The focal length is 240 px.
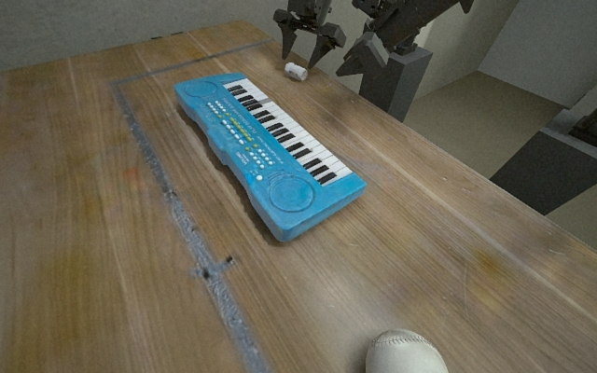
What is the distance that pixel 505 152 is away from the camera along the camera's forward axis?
67.98 inches

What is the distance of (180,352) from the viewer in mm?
263

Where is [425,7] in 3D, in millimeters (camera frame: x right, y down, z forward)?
(187, -263, 350)

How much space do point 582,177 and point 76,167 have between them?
0.992m

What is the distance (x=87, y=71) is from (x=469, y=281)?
958mm

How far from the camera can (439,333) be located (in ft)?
0.913

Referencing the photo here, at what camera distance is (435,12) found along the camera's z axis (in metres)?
0.354

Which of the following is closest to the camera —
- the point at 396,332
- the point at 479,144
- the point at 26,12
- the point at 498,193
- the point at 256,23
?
the point at 396,332

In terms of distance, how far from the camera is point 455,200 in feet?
1.295

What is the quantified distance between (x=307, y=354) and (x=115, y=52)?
3.008ft

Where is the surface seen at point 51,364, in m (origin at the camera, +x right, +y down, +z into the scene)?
(-0.265, 0.191, 0.255)

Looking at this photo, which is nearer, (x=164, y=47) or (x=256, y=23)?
(x=164, y=47)

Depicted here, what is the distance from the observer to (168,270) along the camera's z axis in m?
0.318

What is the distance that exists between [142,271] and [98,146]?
0.298 meters

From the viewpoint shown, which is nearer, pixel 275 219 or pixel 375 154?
pixel 275 219

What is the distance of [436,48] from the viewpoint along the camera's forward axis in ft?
5.797

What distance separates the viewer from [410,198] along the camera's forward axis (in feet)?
1.302

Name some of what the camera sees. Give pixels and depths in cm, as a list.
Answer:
- blue keyboard (266,168): 36.6 cm
- small white cylinder (290,67): 61.1 cm
